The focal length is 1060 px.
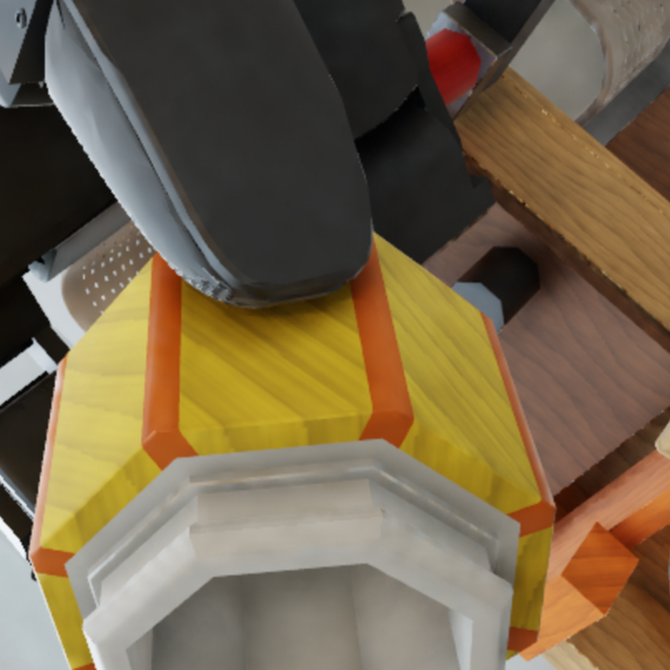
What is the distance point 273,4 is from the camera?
0.329ft

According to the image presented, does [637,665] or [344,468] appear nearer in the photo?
[344,468]

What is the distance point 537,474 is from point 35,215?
95 mm

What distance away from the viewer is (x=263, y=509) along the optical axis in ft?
0.274

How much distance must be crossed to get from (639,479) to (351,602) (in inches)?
5.86

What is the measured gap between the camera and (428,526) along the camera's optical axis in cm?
8.8

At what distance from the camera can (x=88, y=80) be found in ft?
0.295

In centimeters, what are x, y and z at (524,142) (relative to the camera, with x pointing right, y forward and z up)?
(4.3, 25.6, 4.4)

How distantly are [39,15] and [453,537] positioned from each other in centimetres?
5.8

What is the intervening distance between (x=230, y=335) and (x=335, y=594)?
38 millimetres

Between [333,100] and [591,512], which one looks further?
[591,512]

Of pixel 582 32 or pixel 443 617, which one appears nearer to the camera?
pixel 443 617

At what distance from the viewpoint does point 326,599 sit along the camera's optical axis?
0.115m

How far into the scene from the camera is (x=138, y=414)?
0.284ft

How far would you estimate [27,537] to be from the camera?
0.156m

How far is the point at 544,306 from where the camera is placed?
0.805 feet

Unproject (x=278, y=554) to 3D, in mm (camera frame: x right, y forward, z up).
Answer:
(-4, 80, -17)
